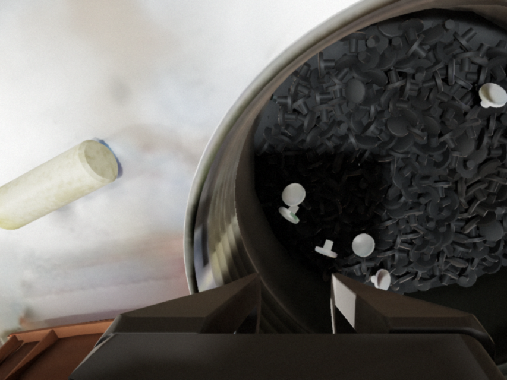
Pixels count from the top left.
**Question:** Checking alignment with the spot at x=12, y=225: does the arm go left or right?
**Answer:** left

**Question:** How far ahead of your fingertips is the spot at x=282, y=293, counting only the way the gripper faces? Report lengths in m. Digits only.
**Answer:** 0.090

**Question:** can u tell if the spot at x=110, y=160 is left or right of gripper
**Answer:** left

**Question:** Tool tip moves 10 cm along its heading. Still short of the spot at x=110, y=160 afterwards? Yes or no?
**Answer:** yes

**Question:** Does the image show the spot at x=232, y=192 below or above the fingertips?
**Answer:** above

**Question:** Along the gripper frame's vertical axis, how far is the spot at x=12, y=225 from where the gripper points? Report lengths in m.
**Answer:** 0.044 down

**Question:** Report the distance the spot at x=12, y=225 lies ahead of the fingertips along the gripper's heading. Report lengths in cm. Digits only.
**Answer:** 18.6

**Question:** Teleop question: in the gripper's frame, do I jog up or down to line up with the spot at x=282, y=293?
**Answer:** down

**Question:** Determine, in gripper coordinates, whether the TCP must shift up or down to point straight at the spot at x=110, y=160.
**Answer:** up

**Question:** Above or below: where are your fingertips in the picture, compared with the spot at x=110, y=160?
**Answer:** below

